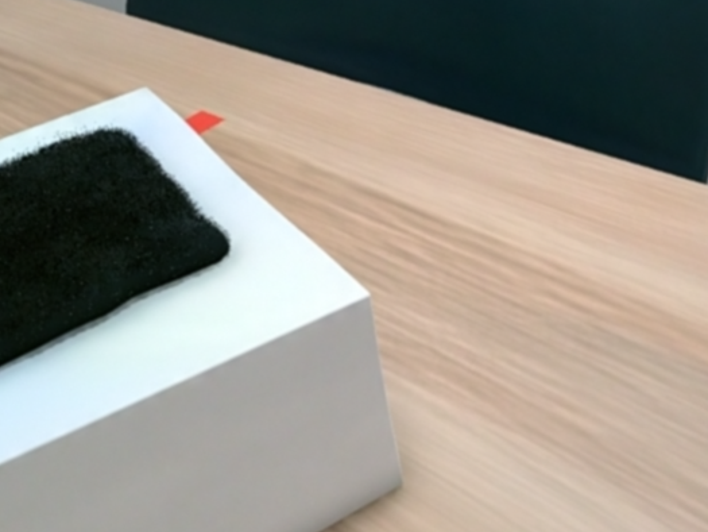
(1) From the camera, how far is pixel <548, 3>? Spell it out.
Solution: forty-seven centimetres
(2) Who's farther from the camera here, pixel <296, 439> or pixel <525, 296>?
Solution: pixel <525, 296>
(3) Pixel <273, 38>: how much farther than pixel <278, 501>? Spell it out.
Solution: thirty-eight centimetres
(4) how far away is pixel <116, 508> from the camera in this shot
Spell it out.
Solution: twenty-one centimetres
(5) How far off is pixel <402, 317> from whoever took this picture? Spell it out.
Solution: thirty-three centimetres
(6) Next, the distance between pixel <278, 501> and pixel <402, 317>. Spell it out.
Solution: ten centimetres
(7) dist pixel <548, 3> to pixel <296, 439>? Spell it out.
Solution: thirty-two centimetres
